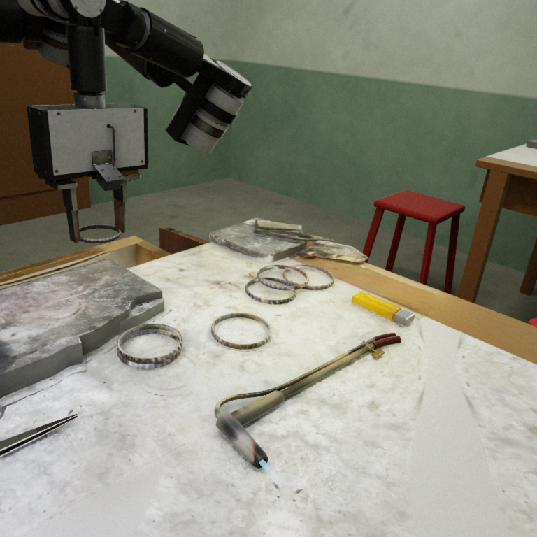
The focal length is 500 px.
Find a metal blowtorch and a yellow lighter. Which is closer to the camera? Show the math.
Metal blowtorch: pixel (242, 414), depth ≈ 39.4 cm
Yellow lighter: pixel (386, 312), depth ≈ 57.2 cm
Compare the depths: 39.4 < 57.2
Closer to the camera: metal blowtorch
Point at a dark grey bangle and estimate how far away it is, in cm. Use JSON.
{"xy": [118, 230], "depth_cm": 72.0}
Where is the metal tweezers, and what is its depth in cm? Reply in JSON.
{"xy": [29, 435], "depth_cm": 36.3}
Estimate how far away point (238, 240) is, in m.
0.727
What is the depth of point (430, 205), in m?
2.150
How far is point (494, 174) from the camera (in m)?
1.480
